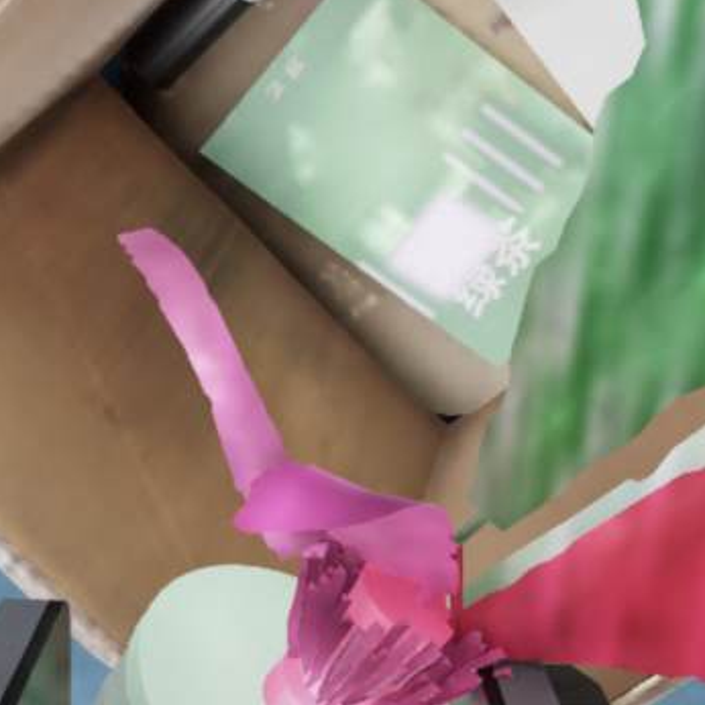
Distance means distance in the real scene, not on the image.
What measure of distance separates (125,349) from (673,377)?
0.175 metres

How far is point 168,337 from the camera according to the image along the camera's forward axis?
299 millimetres

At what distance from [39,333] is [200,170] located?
0.101 meters

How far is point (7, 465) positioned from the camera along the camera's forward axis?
0.240 m

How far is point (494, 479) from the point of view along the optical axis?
0.133m

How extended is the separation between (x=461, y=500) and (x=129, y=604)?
4.14 inches

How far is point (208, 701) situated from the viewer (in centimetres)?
14.0

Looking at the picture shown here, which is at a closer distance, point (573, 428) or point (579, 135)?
point (573, 428)

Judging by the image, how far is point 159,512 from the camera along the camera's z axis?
10.35 inches

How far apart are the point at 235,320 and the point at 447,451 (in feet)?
0.237

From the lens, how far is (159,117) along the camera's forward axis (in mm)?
354

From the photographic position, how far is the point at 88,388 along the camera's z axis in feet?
0.882

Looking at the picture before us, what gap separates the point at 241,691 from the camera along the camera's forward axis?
144 mm

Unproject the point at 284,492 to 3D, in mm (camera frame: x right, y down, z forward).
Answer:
(-5, 10, 101)

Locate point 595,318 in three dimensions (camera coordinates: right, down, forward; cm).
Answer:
(2.1, -0.3, 12.5)
